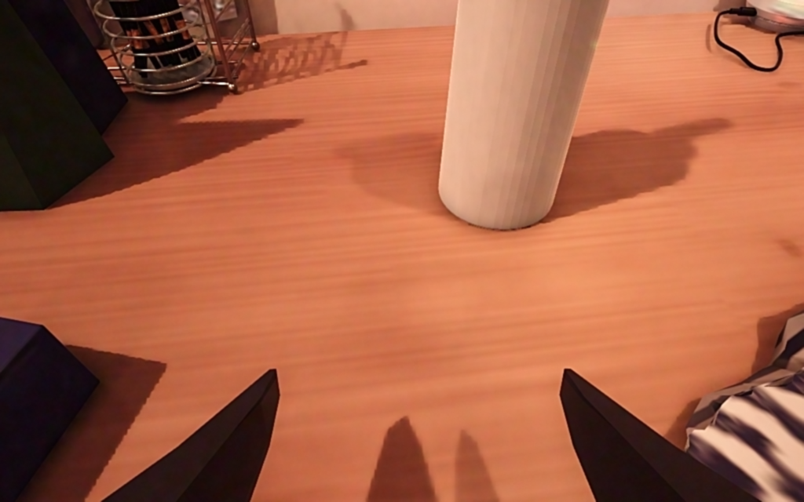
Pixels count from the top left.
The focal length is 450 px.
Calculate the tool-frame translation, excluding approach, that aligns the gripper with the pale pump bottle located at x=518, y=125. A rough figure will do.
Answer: Right by 5 centimetres, then up by 6 centimetres
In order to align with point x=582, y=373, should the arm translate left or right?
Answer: Right
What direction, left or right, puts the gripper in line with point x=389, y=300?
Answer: Left
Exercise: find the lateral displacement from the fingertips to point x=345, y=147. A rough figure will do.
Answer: Left by 5 centimetres
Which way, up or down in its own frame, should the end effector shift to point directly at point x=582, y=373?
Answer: Down
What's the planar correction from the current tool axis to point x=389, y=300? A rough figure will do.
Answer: Left by 1 centimetre, then down by 2 centimetres
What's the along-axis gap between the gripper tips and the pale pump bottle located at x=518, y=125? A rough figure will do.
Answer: 11 centimetres
